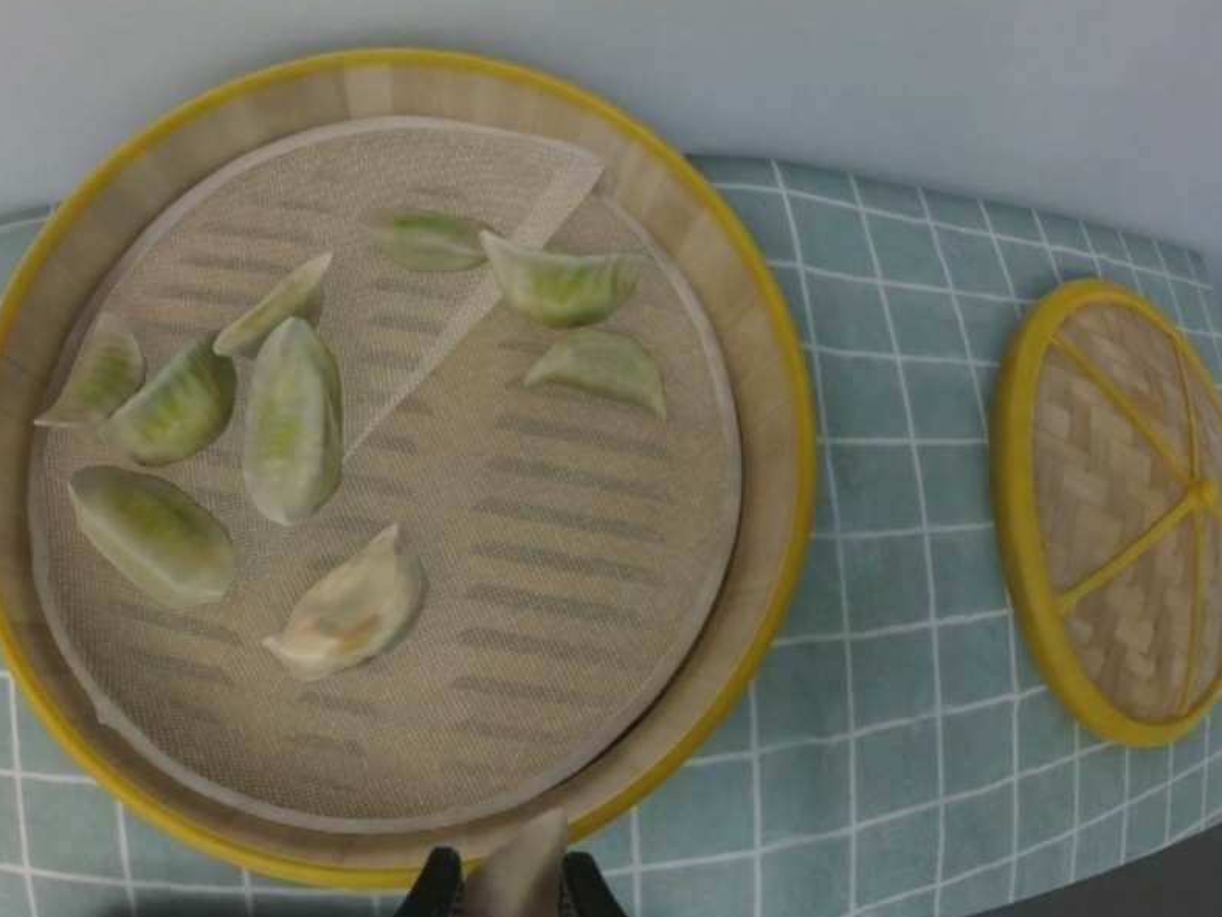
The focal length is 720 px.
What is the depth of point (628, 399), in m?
0.23
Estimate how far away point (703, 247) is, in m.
0.22
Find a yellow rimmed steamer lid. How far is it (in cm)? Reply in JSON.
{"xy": [1125, 456], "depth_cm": 26.0}
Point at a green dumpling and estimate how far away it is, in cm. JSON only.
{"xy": [188, 399], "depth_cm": 20.2}
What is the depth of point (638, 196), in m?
0.23
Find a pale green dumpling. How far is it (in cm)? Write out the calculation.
Position in the image: (284, 467)
Endpoints: (292, 316), (292, 525)
Span in the image = 525 - 316 = 209 px
Physical span: about 6.0 cm
Depth = focal length * physical span / span in the image = 720 * 6.0 / 209 = 20.7 cm
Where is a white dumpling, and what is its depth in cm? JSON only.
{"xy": [310, 646], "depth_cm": 19.3}
